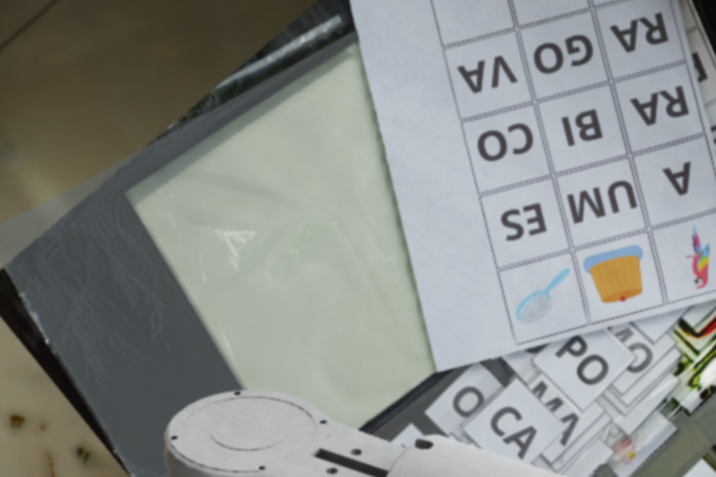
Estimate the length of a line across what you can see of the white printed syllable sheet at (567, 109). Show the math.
Actual span: about 21.1 cm
Edge pixels: (385, 156), (698, 77)
Span in pixels = sqrt((698 - 385)^2 + (156 - 77)^2) = 323 px
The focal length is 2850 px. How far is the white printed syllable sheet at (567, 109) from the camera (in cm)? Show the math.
Depth = focal length * actual span / span in pixels = 2850 * 21.1 / 323 = 186.2 cm
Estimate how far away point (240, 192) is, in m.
1.88
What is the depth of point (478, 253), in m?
1.85
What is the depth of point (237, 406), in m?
1.44
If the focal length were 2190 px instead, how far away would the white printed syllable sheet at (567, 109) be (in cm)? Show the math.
Depth = focal length * actual span / span in pixels = 2190 * 21.1 / 323 = 143.1 cm
